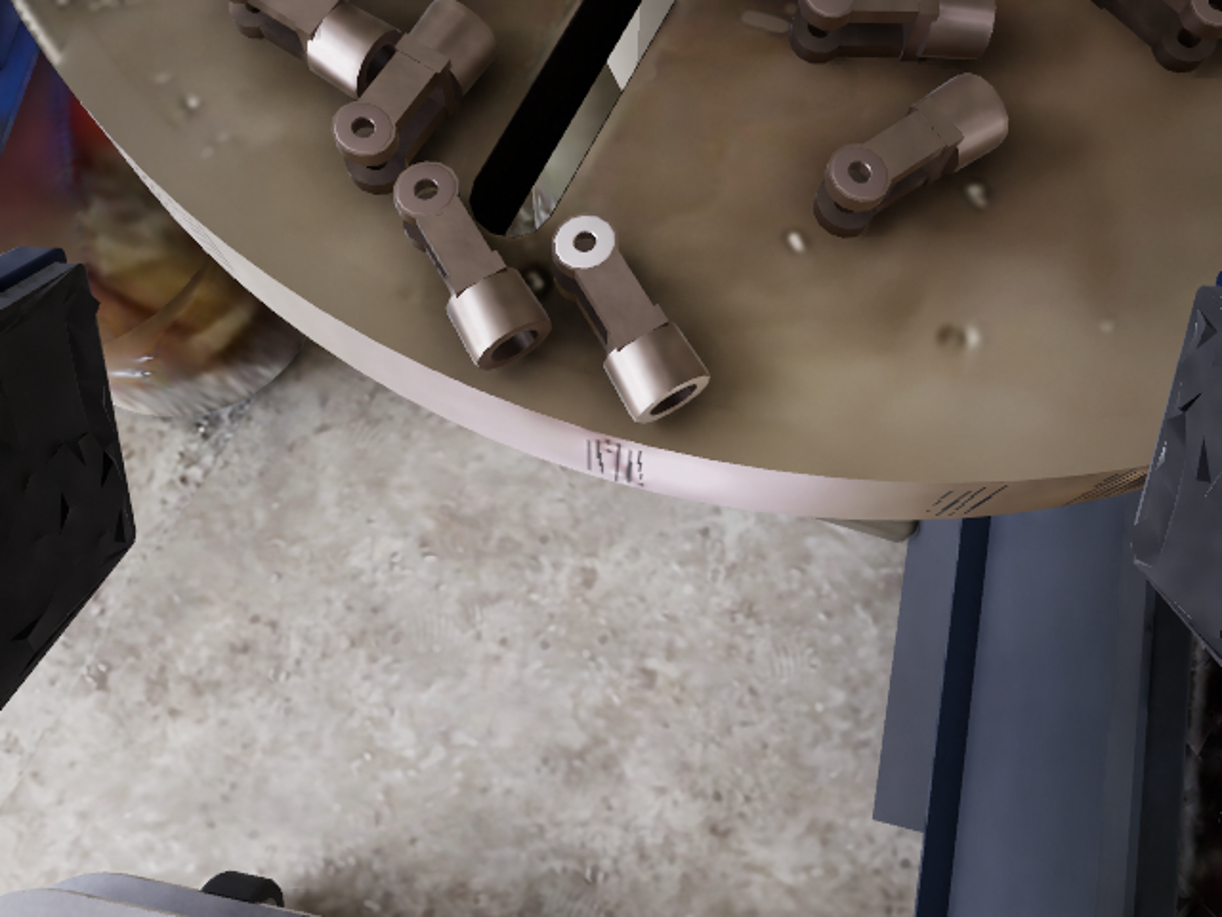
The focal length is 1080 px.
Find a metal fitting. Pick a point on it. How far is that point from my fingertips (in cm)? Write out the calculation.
Where the fingertips would meet: at (639, 417), depth ≈ 9.1 cm
Metal fitting: at (432, 228), depth ≈ 17.0 cm
Ahead = object depth - fingertip depth = 17.0 - 9.1 = 7.9 cm
Right of the fingertips ≈ -3.0 cm
Down from the fingertips ≈ -3.3 cm
Distance = √(ahead² + right² + down²) = √(7.9² + (-3.0)² + (-3.3)²) = 9.1 cm
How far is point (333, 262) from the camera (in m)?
0.182
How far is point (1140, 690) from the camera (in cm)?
32.6
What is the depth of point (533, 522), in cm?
105.0
